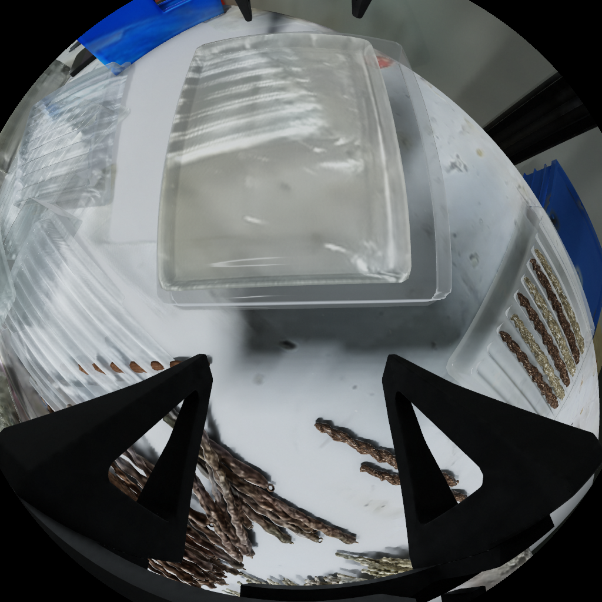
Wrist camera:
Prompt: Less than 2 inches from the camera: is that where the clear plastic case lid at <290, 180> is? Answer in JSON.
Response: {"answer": false}

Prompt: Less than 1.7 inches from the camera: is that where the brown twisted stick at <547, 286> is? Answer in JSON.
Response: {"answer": false}

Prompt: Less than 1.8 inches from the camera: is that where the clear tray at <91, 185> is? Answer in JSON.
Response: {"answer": false}

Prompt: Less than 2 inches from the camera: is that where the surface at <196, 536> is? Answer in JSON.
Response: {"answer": false}

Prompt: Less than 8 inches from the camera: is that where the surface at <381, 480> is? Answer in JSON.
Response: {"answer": true}

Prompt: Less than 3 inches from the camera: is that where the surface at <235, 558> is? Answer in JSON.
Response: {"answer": false}

